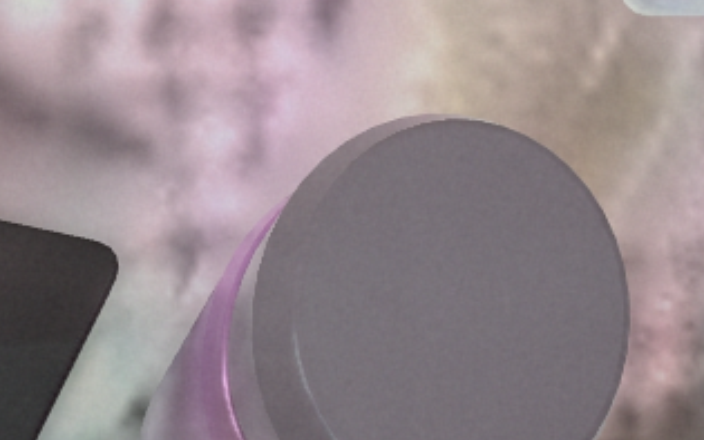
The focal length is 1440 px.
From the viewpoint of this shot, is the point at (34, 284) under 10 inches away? No.
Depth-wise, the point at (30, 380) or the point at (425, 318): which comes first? point at (425, 318)
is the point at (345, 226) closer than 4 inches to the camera No.
